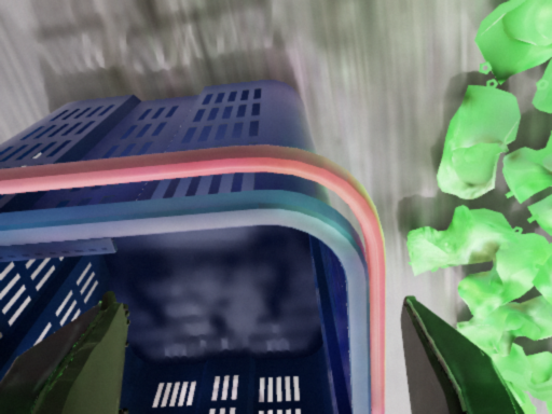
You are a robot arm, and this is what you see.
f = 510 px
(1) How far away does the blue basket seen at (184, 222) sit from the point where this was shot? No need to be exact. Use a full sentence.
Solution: Looking through the camera, the blue basket seen at (184, 222) is about 13 centimeters away.
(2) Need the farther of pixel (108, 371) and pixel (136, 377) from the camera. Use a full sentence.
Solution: Of the two, pixel (108, 371) and pixel (136, 377), the farther is pixel (136, 377).
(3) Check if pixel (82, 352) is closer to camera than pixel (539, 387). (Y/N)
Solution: Y
